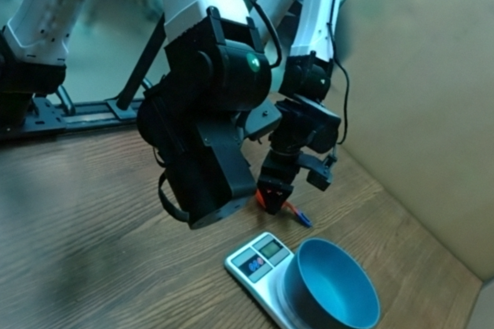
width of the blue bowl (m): 0.16
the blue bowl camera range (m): 0.82
